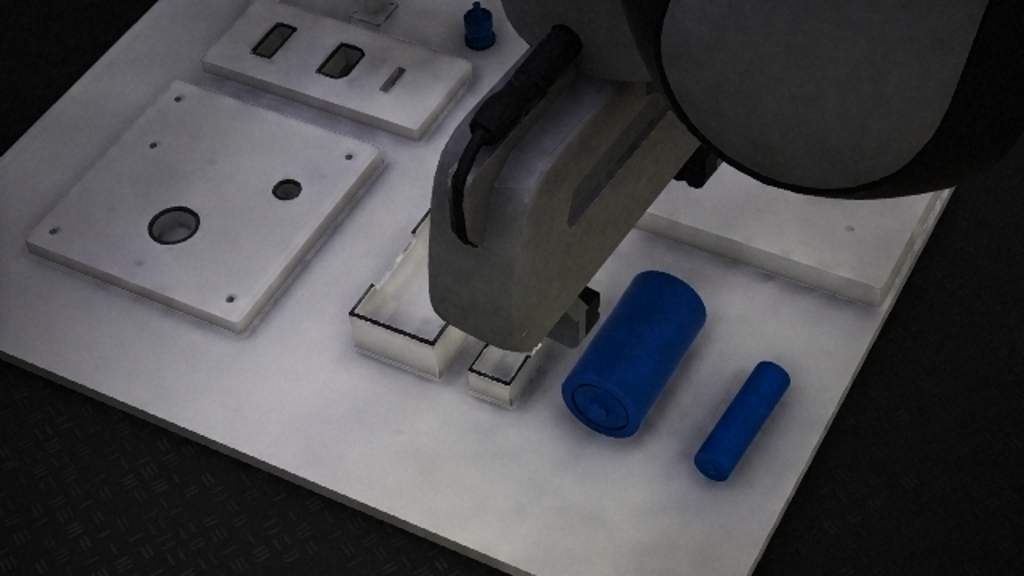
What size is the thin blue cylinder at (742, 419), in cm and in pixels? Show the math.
Physical span ≈ 5.1 cm
Edges: (705, 475), (779, 365)
Span in pixels = √((779 − 705)² + (475 − 365)²) = 133 px
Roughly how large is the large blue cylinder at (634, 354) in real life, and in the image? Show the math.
Physical span ≈ 6.6 cm
Edges: (587, 426), (683, 281)
Span in pixels = √((683 − 587)² + (426 − 281)²) = 174 px
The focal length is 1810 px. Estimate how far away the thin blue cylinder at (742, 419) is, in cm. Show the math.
Distance from the camera = focal length × physical span ÷ span in pixels = 1810 × 5.1 ÷ 133 = 69.4 cm
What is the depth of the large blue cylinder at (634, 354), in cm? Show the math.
Distance from the camera = focal length × physical span ÷ span in pixels = 1810 × 6.6 ÷ 174 = 68.7 cm
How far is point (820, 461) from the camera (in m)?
0.670
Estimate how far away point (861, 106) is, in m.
0.384
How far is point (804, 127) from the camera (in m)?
0.392
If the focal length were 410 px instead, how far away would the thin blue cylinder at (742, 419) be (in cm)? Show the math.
Distance from the camera = focal length × physical span ÷ span in pixels = 410 × 5.1 ÷ 133 = 15.7 cm
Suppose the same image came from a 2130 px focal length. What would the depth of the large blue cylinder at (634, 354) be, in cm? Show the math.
Distance from the camera = focal length × physical span ÷ span in pixels = 2130 × 6.6 ÷ 174 = 80.8 cm
